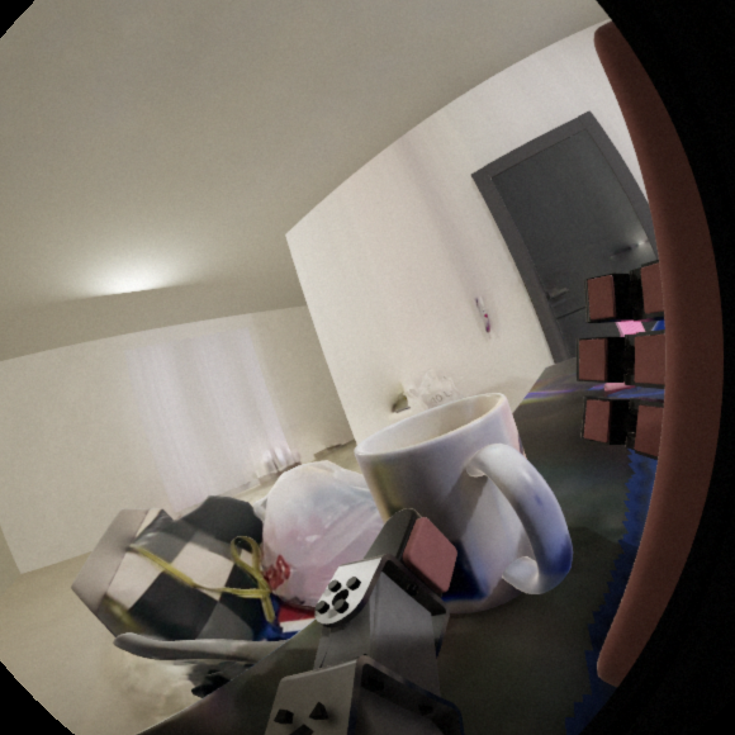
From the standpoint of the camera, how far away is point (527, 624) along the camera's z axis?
0.114m

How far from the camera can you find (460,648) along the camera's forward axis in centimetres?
11.7

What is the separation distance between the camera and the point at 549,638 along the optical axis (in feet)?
0.325

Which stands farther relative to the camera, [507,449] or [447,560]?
[507,449]

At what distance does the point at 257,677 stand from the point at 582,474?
0.268 metres

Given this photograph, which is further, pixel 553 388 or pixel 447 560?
pixel 553 388

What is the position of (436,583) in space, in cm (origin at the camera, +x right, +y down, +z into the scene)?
(2.1, 6.8, 9.1)

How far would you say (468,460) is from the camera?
138 millimetres

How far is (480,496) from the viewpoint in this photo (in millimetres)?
138

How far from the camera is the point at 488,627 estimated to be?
12.4 centimetres

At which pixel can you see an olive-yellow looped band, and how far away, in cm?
[254, 543], 78.8 cm

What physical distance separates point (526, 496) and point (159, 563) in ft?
3.072

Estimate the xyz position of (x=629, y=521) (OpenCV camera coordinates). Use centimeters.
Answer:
(14.8, 9.1, 14.1)

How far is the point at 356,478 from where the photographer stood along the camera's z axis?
91.4 cm

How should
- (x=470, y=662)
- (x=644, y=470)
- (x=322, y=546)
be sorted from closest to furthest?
(x=470, y=662) → (x=644, y=470) → (x=322, y=546)

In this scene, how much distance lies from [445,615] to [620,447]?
239 mm

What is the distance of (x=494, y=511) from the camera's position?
0.138 meters
